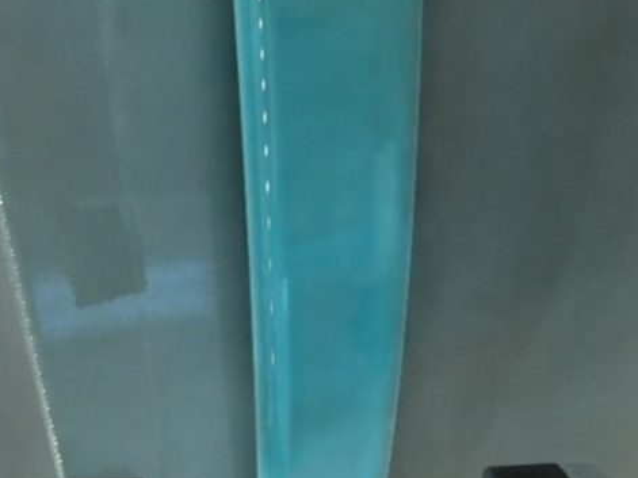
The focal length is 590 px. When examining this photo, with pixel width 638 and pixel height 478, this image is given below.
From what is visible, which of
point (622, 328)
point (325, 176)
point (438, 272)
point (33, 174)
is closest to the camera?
point (325, 176)

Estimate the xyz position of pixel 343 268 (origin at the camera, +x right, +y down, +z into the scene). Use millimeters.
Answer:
(3, 4, 78)

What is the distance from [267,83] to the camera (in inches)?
2.60

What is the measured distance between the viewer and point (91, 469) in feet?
0.404

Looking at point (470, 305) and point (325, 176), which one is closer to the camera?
point (325, 176)

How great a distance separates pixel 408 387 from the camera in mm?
139

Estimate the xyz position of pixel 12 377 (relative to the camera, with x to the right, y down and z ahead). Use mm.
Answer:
(-104, 47, 207)

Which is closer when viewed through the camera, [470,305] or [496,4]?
[496,4]

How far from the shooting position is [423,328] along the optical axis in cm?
13.2

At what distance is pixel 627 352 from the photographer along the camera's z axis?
0.514 feet

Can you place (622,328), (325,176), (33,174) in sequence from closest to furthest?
(325,176)
(33,174)
(622,328)

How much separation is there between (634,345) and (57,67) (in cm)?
15.1

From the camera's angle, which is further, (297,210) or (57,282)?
(57,282)

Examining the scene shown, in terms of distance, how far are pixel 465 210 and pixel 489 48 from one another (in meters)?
0.033

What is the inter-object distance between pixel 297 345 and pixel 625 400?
0.126 m

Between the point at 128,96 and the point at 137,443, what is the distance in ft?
0.234

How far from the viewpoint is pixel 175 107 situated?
0.315 feet

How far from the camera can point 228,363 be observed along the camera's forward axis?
0.121 meters

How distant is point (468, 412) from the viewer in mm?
149

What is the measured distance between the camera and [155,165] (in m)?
0.099

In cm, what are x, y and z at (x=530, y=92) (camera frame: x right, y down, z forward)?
(4.1, -2.9, 11.3)

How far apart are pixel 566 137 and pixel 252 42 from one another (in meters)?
0.081

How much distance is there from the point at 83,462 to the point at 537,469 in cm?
8.8
